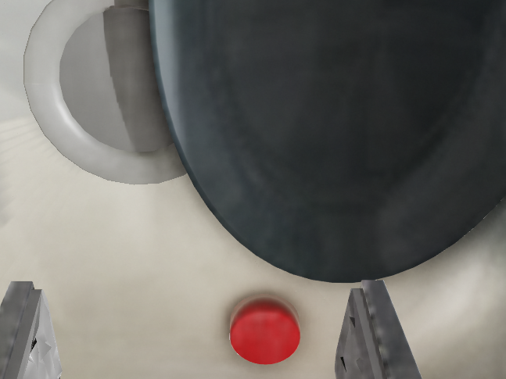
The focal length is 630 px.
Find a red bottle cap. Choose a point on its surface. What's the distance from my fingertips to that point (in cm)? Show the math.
Where the fingertips would meet: pixel (197, 329), depth ≈ 12.2 cm
Red bottle cap: pixel (259, 337), depth ≈ 29.8 cm
Ahead = object depth - fingertip depth = 29.8 - 12.2 = 17.6 cm
Right of the fingertips ≈ 2.7 cm
Down from the fingertips ≈ 3.0 cm
Straight-line distance = √(ahead² + right² + down²) = √(17.6² + 2.7² + 3.0²) = 18.1 cm
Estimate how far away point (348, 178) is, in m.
0.264
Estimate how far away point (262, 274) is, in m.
0.297
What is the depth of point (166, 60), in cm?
23.5
